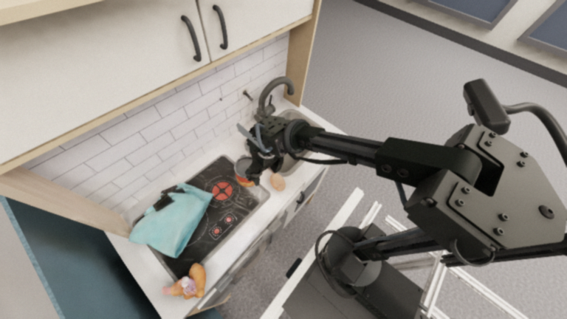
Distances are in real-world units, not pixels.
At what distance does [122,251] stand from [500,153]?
630 mm

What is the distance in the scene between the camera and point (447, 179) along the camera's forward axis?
13.7cm

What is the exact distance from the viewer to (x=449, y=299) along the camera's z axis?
1.003 meters

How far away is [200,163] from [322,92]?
57.23 inches

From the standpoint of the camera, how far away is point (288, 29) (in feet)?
1.482

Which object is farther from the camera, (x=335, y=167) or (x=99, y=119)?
(x=335, y=167)

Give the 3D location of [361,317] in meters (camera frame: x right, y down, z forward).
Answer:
(0.161, 0.327, 0.417)

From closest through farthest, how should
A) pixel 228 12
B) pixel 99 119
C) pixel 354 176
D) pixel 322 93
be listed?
pixel 99 119, pixel 228 12, pixel 354 176, pixel 322 93

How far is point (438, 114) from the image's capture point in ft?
5.680

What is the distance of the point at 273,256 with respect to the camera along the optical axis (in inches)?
41.07

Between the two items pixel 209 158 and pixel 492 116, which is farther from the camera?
pixel 209 158

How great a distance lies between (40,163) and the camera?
0.303 metres

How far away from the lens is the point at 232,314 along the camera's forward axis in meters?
0.904

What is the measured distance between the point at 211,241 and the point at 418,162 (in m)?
0.451

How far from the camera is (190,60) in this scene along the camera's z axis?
12.63 inches

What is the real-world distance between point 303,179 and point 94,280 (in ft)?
1.605

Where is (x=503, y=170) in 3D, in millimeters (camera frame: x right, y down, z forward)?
(156, 8, 144)
